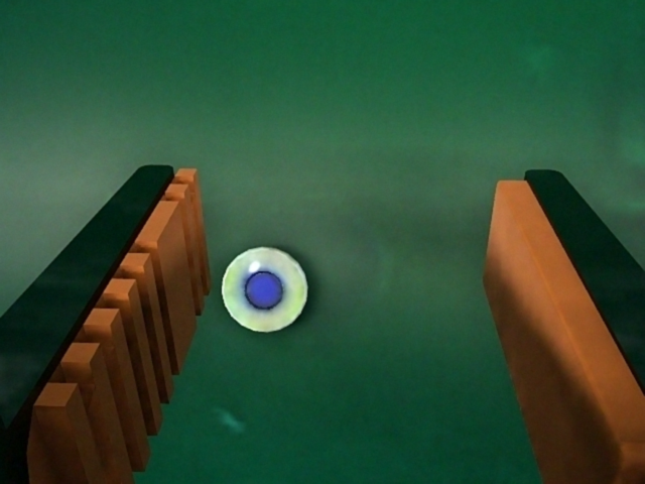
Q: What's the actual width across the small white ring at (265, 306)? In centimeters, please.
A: 1.5
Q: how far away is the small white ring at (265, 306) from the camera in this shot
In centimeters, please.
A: 10.5
